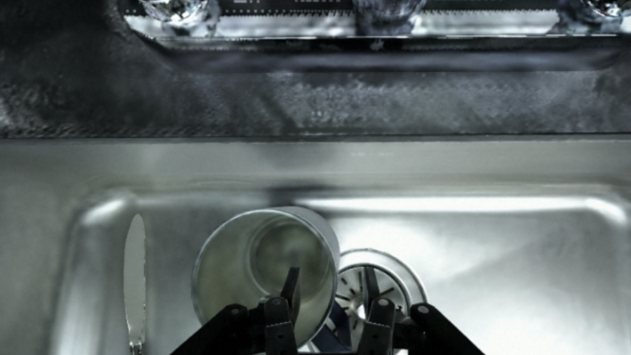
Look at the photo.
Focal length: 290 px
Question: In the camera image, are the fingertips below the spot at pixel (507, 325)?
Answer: No.

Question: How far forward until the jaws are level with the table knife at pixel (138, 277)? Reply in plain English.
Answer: Depth-wise, along the approach, the table knife lies in front of the fingers by 70 millimeters.

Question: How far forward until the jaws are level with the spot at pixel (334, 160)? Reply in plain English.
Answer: Depth-wise, along the approach, the spot at pixel (334, 160) lies in front of the fingers by 26 millimeters.

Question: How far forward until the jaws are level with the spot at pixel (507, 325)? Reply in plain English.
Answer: Depth-wise, along the approach, the spot at pixel (507, 325) lies in front of the fingers by 52 millimeters.

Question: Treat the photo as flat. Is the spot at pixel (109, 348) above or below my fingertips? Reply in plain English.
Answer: In the photo, the spot at pixel (109, 348) is below the fingertips.

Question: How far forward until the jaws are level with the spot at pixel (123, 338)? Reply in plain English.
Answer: Depth-wise, along the approach, the spot at pixel (123, 338) lies in front of the fingers by 54 millimeters.

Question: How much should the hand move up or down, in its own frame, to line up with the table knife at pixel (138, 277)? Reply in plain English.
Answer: The gripper's vertical error to the table knife at pixel (138, 277), expressed in its own frame, is 37 millimeters down.

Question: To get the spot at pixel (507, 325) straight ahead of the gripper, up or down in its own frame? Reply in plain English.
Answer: In the tool frame, the vertical direction toward the spot at pixel (507, 325) is down.

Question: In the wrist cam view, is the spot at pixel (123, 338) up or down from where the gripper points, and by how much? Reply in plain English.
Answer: In the gripper's frame, the spot at pixel (123, 338) sits relative to its pointing line, up or down, at 89 millimeters down.

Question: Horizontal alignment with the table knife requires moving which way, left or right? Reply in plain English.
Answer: To line up with the table knife, the gripper must shift left.

